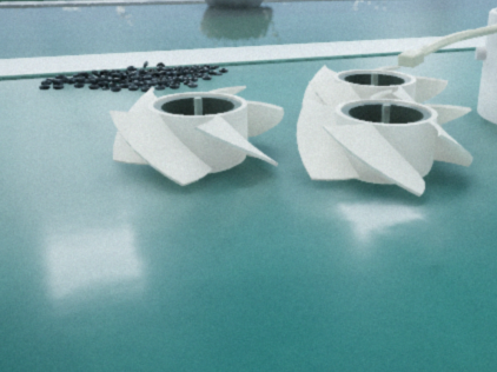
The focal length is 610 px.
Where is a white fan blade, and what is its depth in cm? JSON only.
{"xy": [146, 133], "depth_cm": 14.5}
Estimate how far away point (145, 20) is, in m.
0.463
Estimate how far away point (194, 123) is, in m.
0.146
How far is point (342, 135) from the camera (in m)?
0.137
